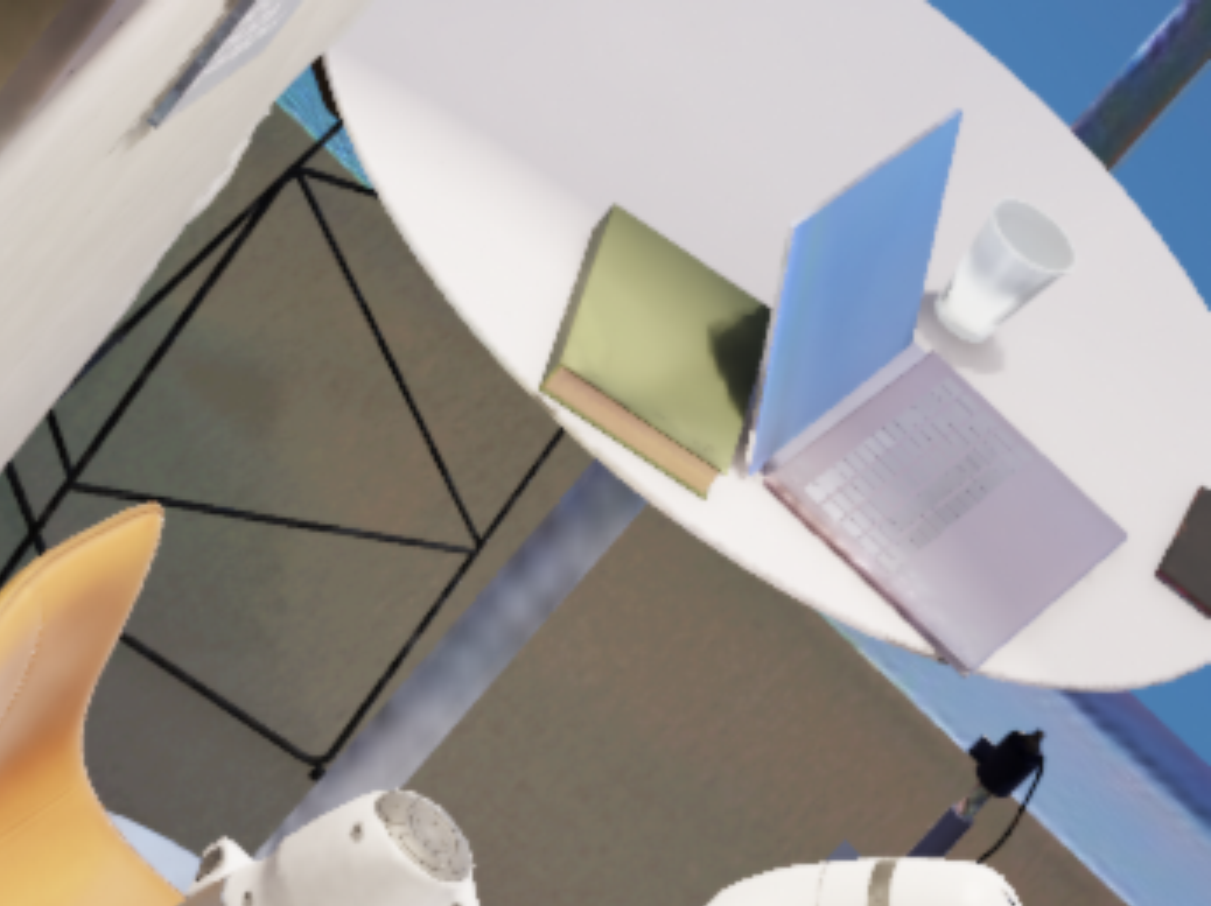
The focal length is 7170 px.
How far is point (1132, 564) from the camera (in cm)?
542.8
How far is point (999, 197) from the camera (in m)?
5.70
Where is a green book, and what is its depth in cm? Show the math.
Pixel: (680, 327)
Opposite edges: (570, 292), (745, 409)
Size in the image = sqrt((745 - 570)^2 + (409 - 292)^2) = 211 px
Real size ≈ 15.3 cm
Depth = focal length * real size / size in the image = 7170 * 15.3 / 211 = 519.9 cm
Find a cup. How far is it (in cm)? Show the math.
Pixel: (988, 274)
Opposite edges: (945, 325), (1053, 217)
Size in the image = sqrt((1053 - 945)^2 + (325 - 217)^2) = 153 px
Real size ≈ 11.7 cm
Depth = focal length * real size / size in the image = 7170 * 11.7 / 153 = 548.3 cm
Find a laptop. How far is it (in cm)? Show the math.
Pixel: (859, 459)
Opposite edges: (819, 203), (994, 653)
Size in the image = sqrt((994 - 819)^2 + (653 - 203)^2) = 483 px
Real size ≈ 35.7 cm
Depth = focal length * real size / size in the image = 7170 * 35.7 / 483 = 530.0 cm
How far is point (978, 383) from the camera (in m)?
5.49
